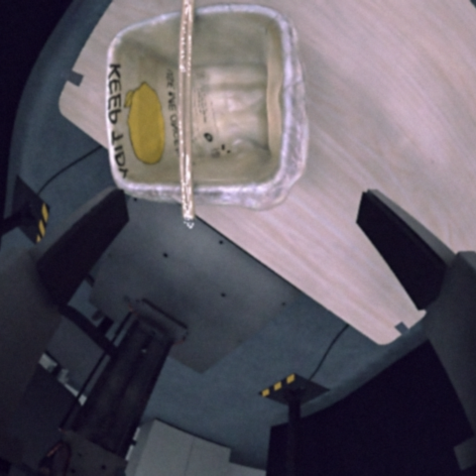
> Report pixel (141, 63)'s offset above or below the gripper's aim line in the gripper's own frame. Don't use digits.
up by eighty-four millimetres
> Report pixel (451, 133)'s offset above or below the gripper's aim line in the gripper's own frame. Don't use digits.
up by thirty-one millimetres
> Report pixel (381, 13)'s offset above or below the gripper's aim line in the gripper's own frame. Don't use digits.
up by one hundred ninety millimetres
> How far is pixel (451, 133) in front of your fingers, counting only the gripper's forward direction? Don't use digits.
two hundred thirty-three millimetres
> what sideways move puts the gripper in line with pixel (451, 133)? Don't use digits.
right by three hundred twelve millimetres
